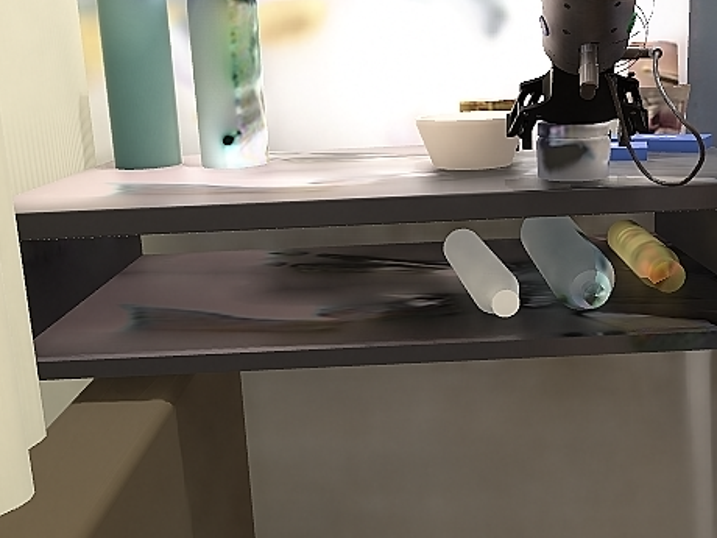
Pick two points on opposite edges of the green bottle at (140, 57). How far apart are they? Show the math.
Real size ≈ 6.9 cm
Opposite edges: (103, 61), (171, 54)
Size in pixels = √((171 − 103)² + (61 − 54)²) = 68 px
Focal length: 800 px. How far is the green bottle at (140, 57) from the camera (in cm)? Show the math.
Depth = focal length × real size / size in pixels = 800 × 6.9 / 68 = 81.2 cm
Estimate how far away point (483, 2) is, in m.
0.946
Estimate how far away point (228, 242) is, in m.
1.009
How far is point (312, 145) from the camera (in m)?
0.983
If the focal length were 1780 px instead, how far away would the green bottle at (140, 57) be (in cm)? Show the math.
Depth = focal length × real size / size in pixels = 1780 × 6.9 / 68 = 180.6 cm
